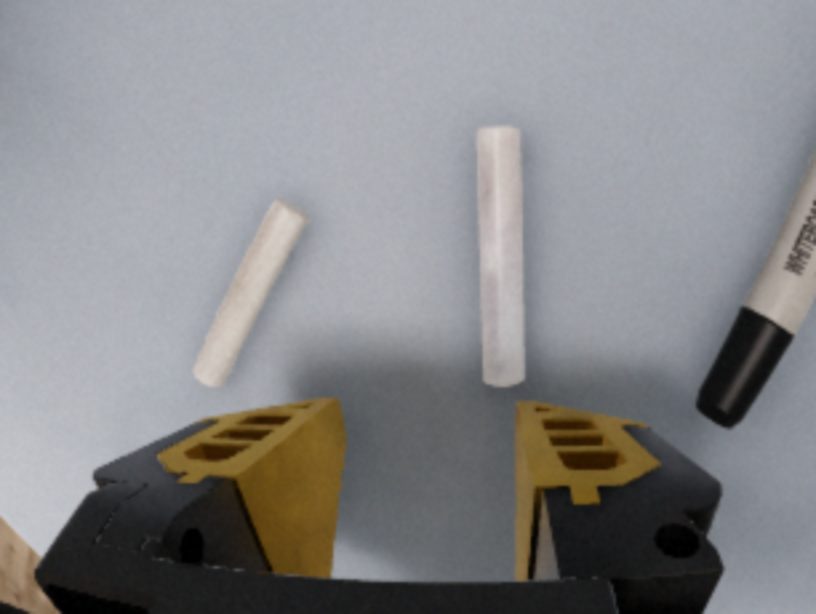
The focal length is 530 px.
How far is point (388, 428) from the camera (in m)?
0.14
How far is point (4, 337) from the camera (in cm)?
14.2
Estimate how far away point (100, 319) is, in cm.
13.8
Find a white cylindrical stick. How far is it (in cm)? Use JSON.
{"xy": [500, 252], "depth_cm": 12.0}
